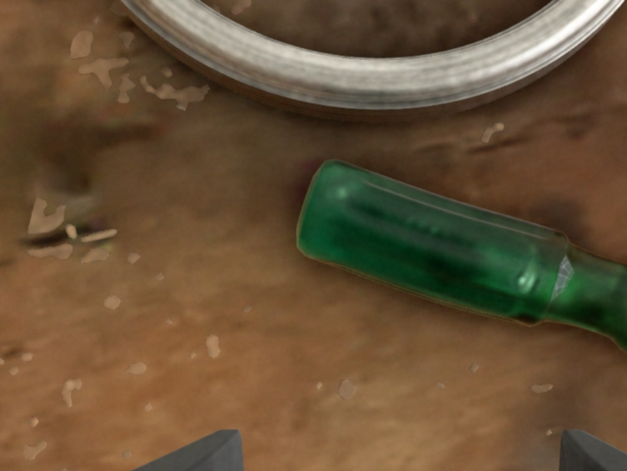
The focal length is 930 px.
* **hand lateral shift for the silver metal ring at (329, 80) (centimeters; use signs: + is right):** -2
* **lateral and vertical fingertip move to the spot at (248, 83) (centimeters; use signs: + is right and down):** (-4, -3)
* **gripper-frame up/down to the silver metal ring (centimeters; use signs: + is down):** -3
* **range to the green handled screwdriver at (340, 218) from gripper tips (centimeters):** 9
* **jaw tips to the spot at (248, 83) forward along the gripper's pointing direction (centimeters):** 11
* **the spot at (570, 257) lateral offset relative to the gripper (centimeters; count right as positive):** +4
